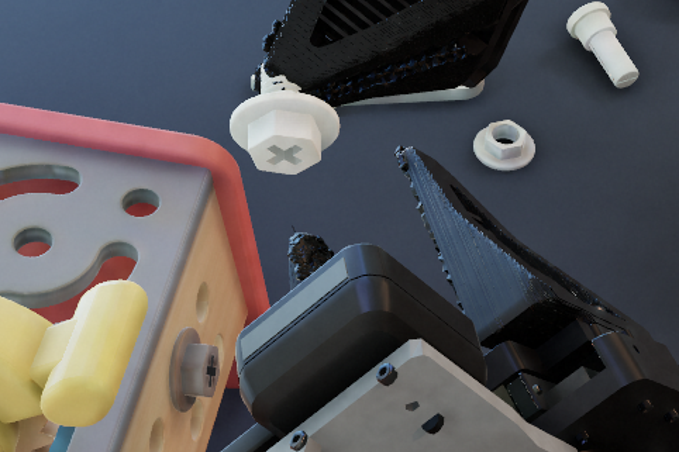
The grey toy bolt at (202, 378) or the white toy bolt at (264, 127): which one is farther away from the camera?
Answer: grey toy bolt
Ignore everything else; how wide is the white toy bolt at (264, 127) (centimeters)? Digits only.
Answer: 2.9
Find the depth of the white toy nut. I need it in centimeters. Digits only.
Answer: 95.2
